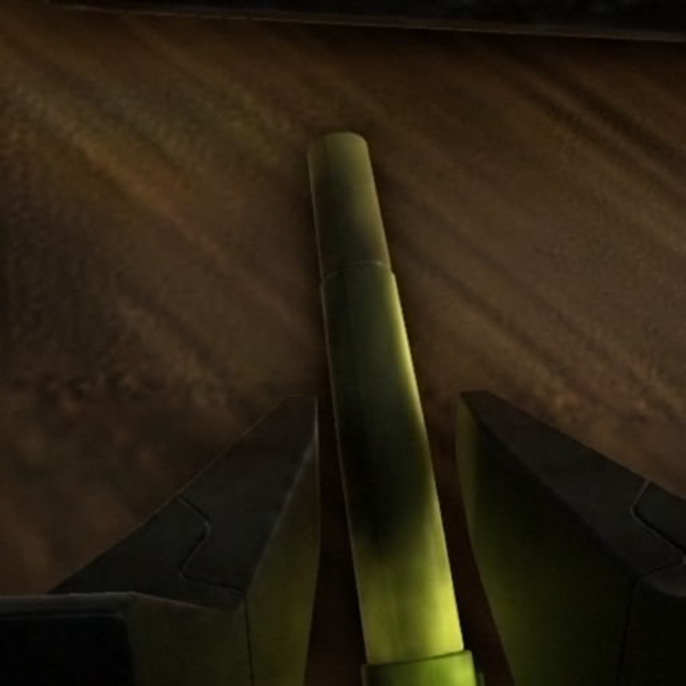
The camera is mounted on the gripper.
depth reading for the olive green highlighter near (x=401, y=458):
0.108 metres
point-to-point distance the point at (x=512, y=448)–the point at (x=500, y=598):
0.019 metres
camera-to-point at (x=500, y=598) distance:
0.091 metres
